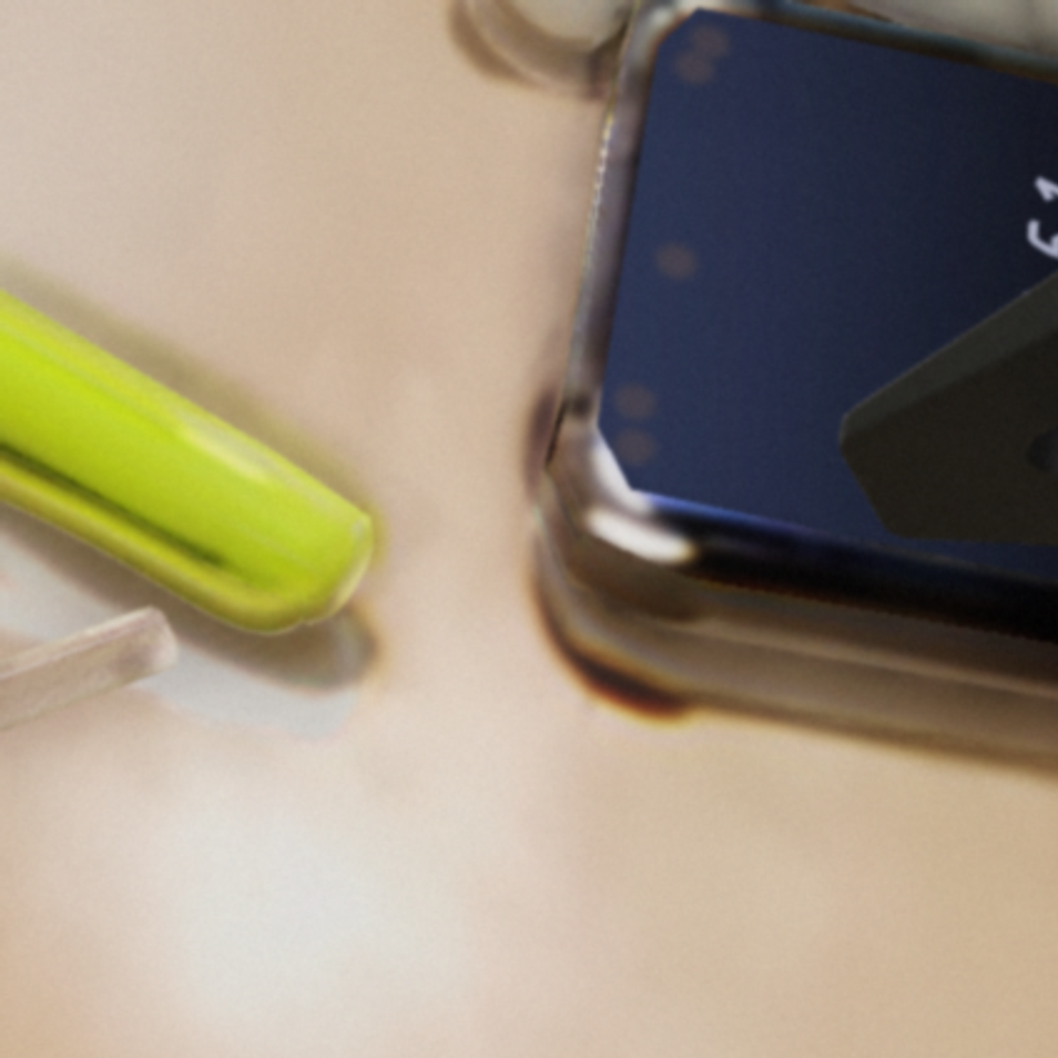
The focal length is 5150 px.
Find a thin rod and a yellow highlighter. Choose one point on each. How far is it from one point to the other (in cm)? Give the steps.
Thin rod: pixel (83, 665), depth ≈ 52.9 cm
Yellow highlighter: pixel (150, 449), depth ≈ 53.5 cm
Offset across the image ≈ 2.3 cm
Depth offset = 53.5 − 52.9 = 0.6 cm
Total distance = √(offset across the image² + depth offset²) = √(2.3² + 0.6²) = 2.4 cm
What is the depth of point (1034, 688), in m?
0.56
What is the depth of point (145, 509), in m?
0.54
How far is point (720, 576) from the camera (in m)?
0.55
